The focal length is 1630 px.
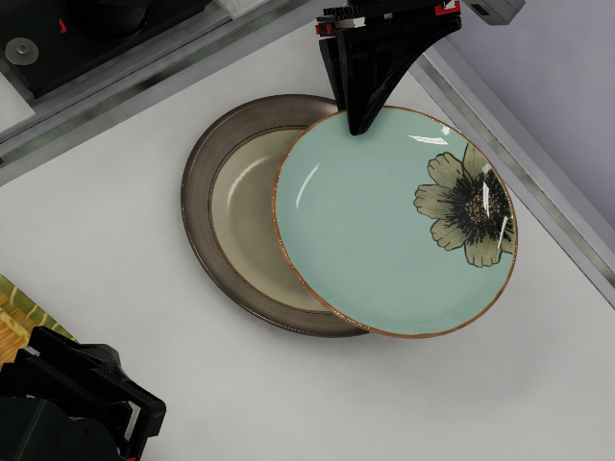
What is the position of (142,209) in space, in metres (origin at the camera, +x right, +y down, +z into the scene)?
(-0.134, -0.017, 1.323)

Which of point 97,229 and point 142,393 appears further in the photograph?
point 97,229

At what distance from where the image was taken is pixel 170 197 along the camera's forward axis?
4.384 feet

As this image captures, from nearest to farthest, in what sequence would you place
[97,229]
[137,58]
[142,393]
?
[142,393] → [97,229] → [137,58]

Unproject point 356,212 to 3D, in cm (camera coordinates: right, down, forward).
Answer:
(3.8, -1.4, 126.5)

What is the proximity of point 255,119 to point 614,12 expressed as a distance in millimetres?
309

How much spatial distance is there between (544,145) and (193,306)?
1.269 ft

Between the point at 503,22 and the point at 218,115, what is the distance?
25.8cm

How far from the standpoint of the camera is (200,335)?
1284 millimetres

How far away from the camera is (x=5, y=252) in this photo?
4.173ft

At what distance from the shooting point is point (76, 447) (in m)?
0.806

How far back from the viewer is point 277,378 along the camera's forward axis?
50.58 inches

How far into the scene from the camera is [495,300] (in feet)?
4.075

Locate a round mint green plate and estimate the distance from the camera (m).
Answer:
(401, 185), 1.285 m

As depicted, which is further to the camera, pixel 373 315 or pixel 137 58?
pixel 137 58

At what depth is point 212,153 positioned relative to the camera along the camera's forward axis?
4.385ft

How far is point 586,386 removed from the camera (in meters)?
1.360

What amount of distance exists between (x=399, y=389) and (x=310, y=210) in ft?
0.557
